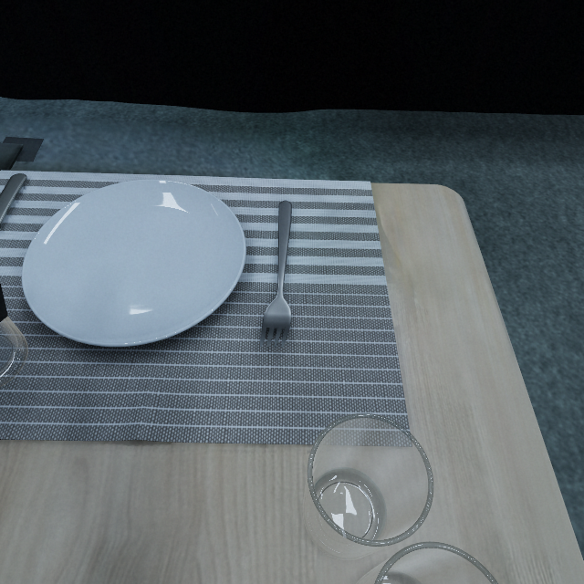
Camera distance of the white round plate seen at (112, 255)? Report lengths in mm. About 428 millimetres.
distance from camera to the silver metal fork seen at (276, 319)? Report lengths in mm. About 398 millimetres.
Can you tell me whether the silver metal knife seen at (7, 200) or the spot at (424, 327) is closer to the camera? The spot at (424, 327).
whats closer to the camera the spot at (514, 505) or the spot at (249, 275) The spot at (514, 505).
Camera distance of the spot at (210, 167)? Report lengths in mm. About 1446 millimetres.
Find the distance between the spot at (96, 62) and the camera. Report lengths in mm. About 1233 millimetres.
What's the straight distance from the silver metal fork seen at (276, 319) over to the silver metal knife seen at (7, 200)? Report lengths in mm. About 320 millimetres.
